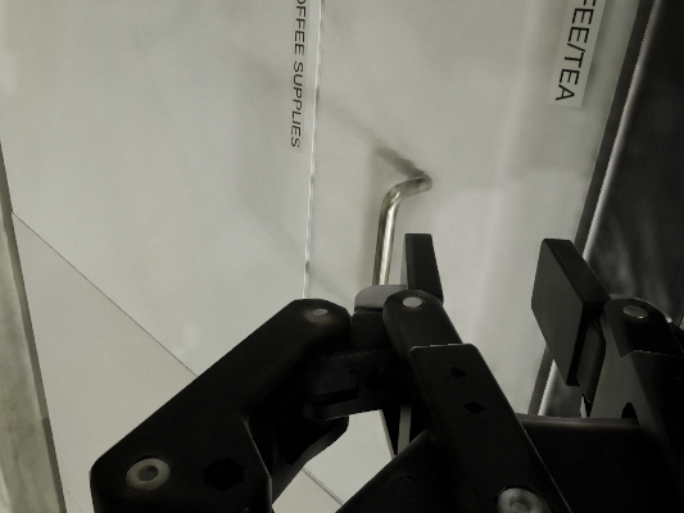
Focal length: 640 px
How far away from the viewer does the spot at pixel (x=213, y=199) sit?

The spot at pixel (x=213, y=199) sits about 45 centimetres away.

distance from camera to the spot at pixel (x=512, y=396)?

About 31 centimetres from the camera.

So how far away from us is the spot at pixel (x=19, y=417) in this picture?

104 centimetres, roughly.

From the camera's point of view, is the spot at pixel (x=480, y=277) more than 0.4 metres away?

No

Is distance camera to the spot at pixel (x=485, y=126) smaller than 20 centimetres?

No

